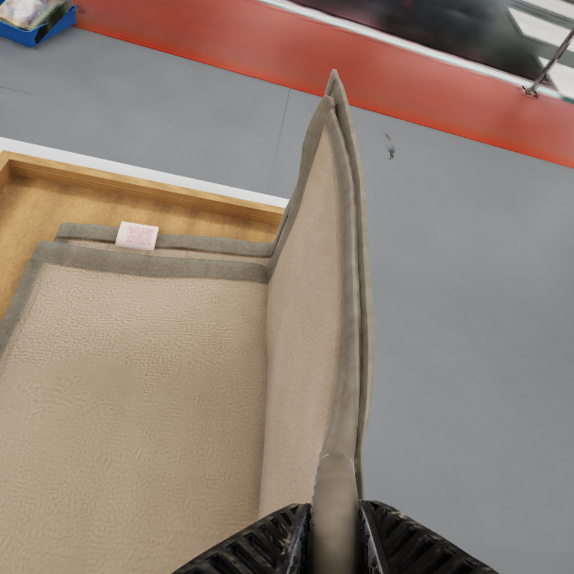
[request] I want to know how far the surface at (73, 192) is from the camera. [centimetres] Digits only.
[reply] 37.2
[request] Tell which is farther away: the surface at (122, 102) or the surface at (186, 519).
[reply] surface at (122, 102)
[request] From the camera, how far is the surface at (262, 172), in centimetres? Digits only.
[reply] 156.9
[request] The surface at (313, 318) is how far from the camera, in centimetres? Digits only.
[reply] 19.9
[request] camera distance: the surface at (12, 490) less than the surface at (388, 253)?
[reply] yep
